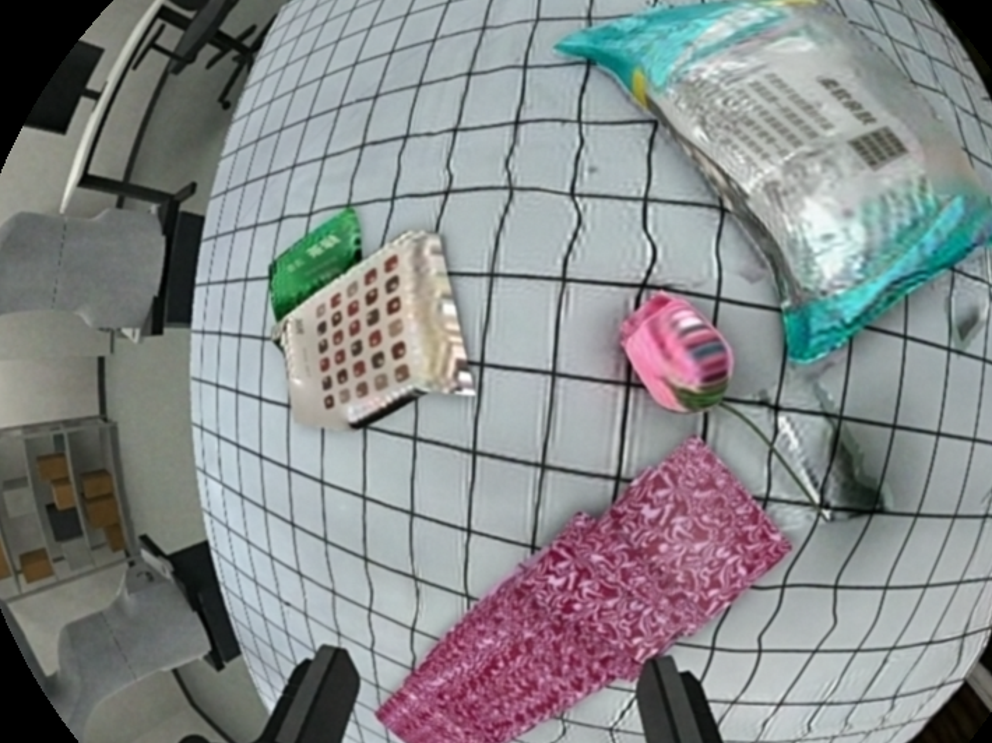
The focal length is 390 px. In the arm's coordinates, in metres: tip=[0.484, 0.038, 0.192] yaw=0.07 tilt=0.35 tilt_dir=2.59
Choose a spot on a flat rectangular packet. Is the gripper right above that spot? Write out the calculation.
Flat rectangular packet: pixel (344, 359)
Where the gripper would land: (562, 534)
Error right in the picture ≈ -0.138 m
Error up in the picture ≈ 0.090 m
Picture right, in the arm's axes = (cos(yaw), sin(yaw)) = (cos(0.07), sin(0.07)) = (0.998, 0.070)
Picture up, in the arm's axes = (-sin(yaw), cos(yaw)) = (-0.070, 0.998)
Move = error right × picture right + error up × picture up = -0.138 × (0.998, 0.070) + 0.090 × (-0.070, 0.998) = (-0.144, 0.080) m
New position = tip + move = (0.484, 0.038) + (-0.144, 0.080) = (0.340, 0.118) m
Distance to move = √((-0.144)² + 0.080²) = 0.165 m
Lined up (within 0.02 m)? 0.165 ≥ 0.02, so no
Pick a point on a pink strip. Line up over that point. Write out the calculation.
Pink strip: pixel (468, 680)
Where the gripper would land: (562, 534)
Error right in the picture ≈ -0.062 m
Error up in the picture ≈ -0.132 m
Picture right, in the arm's axes = (cos(yaw), sin(yaw)) = (cos(0.07), sin(0.07)) = (0.998, 0.070)
Picture up, in the arm's axes = (-sin(yaw), cos(yaw)) = (-0.070, 0.998)
Move = error right × picture right + error up × picture up = -0.062 × (0.998, 0.070) + (-0.132) × (-0.070, 0.998) = (-0.053, -0.136) m
New position = tip + move = (0.484, 0.038) + (-0.053, -0.136) = (0.431, -0.098) m
Distance to move = √((-0.053)² + (-0.136)²) = 0.146 m
Lined up before moving (within 0.02 m)? 0.146 ≥ 0.02, so no
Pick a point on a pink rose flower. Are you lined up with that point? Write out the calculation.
Pink rose flower: pixel (690, 386)
Where the gripper would land: (562, 534)
Error right in the picture ≈ 0.056 m
Error up in the picture ≈ 0.078 m
Picture right, in the arm's axes = (cos(yaw), sin(yaw)) = (cos(0.07), sin(0.07)) = (0.998, 0.070)
Picture up, in the arm's axes = (-sin(yaw), cos(yaw)) = (-0.070, 0.998)
Move = error right × picture right + error up × picture up = 0.056 × (0.998, 0.070) + 0.078 × (-0.070, 0.998) = (0.050, 0.082) m
New position = tip + move = (0.484, 0.038) + (0.050, 0.082) = (0.534, 0.120) m
Distance to move = √(0.050² + 0.082²) = 0.096 m
Lined up (within 0.02 m)? 0.096 ≥ 0.02, so no
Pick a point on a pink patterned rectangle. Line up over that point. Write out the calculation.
Pink patterned rectangle: pixel (693, 495)
Where the gripper would land: (562, 534)
Error right in the picture ≈ 0.065 m
Error up in the picture ≈ 0.024 m
Picture right, in the arm's axes = (cos(yaw), sin(yaw)) = (cos(0.07), sin(0.07)) = (0.998, 0.070)
Picture up, in the arm's axes = (-sin(yaw), cos(yaw)) = (-0.070, 0.998)
Move = error right × picture right + error up × picture up = 0.065 × (0.998, 0.070) + 0.024 × (-0.070, 0.998) = (0.063, 0.029) m
New position = tip + move = (0.484, 0.038) + (0.063, 0.029) = (0.547, 0.067) m
Distance to move = √(0.063² + 0.029²) = 0.069 m
Lined up before moving (within 0.02 m)? 0.069 ≥ 0.02, so no
